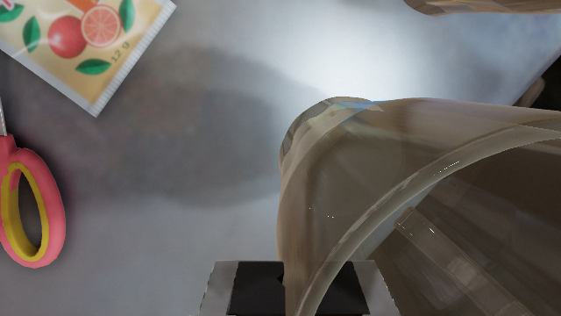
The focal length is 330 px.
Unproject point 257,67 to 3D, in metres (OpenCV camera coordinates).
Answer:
(-0.013, -0.050, 0.180)

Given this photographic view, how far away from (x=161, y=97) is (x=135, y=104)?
0.01 m

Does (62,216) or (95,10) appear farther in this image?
(62,216)

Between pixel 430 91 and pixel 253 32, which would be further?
pixel 430 91

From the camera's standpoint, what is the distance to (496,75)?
198 millimetres

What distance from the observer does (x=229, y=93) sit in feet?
0.60

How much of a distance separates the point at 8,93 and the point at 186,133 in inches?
3.59

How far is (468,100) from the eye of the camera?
20.1 cm

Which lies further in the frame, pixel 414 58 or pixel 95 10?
pixel 414 58

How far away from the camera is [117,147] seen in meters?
0.18

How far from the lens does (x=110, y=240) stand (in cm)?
19.9

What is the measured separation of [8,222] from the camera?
0.18 metres

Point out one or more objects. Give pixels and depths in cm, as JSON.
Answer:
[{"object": "pink handled scissors", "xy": [11, 169], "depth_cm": 17.0}]

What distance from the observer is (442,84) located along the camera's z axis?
0.20 meters

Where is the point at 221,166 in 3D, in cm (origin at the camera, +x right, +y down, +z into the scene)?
(-3.5, 0.5, 19.4)

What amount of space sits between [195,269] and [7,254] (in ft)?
0.36

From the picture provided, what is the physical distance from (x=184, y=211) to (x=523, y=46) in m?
0.23

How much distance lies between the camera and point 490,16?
0.615 feet
